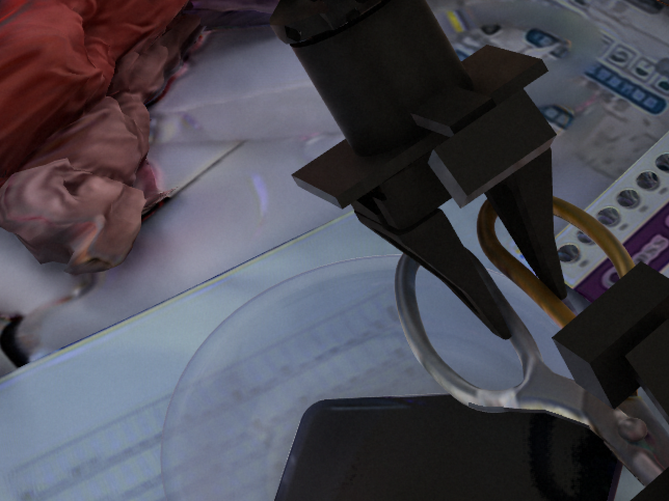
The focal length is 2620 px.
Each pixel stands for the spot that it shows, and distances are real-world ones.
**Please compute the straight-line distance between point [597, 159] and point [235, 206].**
Roughly 0.18 m.

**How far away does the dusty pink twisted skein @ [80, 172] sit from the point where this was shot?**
1.26 m, roughly.

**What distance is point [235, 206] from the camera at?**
The depth is 1.30 m.

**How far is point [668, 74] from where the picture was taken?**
1.29 m or so.

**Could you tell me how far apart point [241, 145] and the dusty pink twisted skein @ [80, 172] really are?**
Around 0.09 m.

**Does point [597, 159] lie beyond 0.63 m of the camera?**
yes

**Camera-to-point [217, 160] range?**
I'd estimate 1.31 m.

